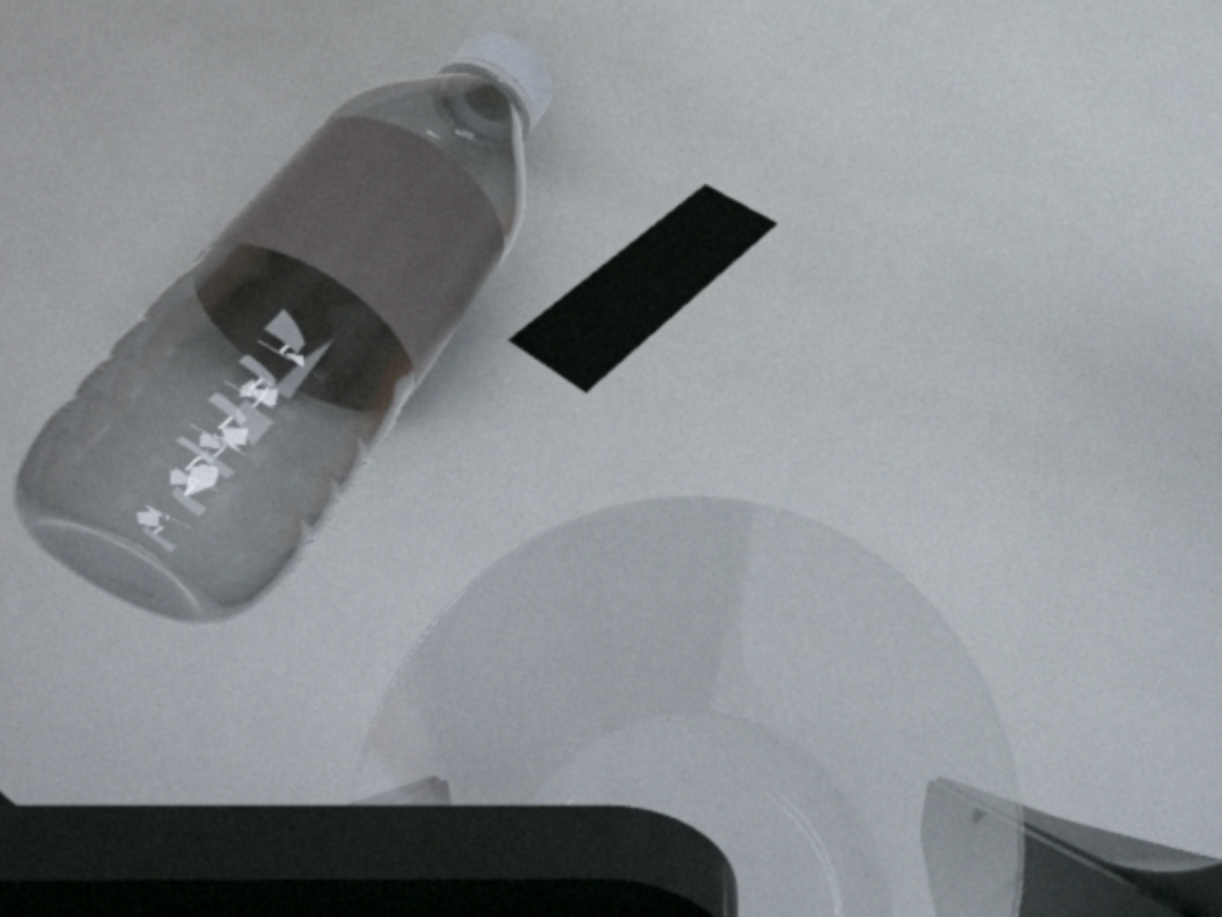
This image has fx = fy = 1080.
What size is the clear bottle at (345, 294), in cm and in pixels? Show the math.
Real size ≈ 16.0 cm
Endpoints: (90, 585), (524, 93)
Size in pixels = sqrt((524 - 90)^2 + (585 - 93)^2) = 656 px
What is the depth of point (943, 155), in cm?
35.7
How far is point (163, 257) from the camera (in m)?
0.309
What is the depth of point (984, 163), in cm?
35.6
